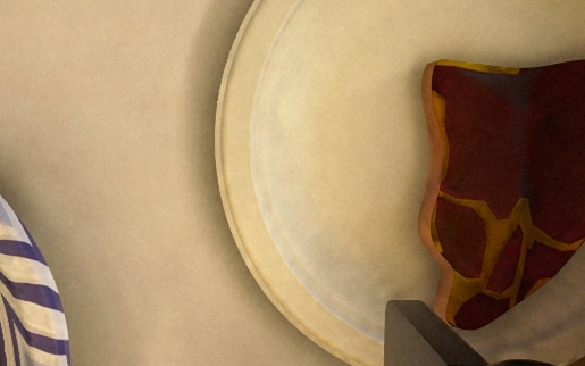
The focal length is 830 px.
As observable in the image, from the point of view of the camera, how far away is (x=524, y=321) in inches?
10.58

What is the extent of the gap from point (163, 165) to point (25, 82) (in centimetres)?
4.9

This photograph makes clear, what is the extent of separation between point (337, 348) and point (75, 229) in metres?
0.088

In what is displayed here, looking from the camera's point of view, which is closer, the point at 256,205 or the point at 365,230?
the point at 256,205

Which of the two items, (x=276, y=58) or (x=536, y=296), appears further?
(x=536, y=296)

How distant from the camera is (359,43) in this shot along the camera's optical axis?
10.21 inches

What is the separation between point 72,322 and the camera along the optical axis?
252 millimetres

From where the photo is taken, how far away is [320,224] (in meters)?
0.261

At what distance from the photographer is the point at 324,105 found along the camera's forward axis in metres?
0.259

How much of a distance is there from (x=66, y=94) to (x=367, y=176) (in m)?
0.097

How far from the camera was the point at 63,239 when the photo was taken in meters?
0.250

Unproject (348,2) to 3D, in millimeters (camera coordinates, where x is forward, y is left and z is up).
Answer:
(254, -17, 55)

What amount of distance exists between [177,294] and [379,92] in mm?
89

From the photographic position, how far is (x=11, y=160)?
24.4 centimetres

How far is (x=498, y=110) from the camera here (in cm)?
26.0

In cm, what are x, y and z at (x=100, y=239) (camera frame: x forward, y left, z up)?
(25.2, 6.0, -1.8)
